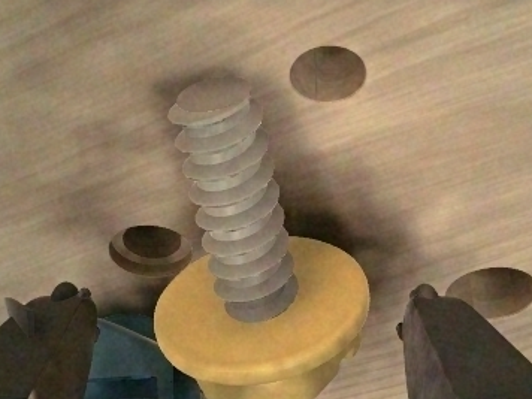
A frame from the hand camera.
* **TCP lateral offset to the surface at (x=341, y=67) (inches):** 0.5 to the right
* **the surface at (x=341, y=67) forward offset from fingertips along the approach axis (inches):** 0.4
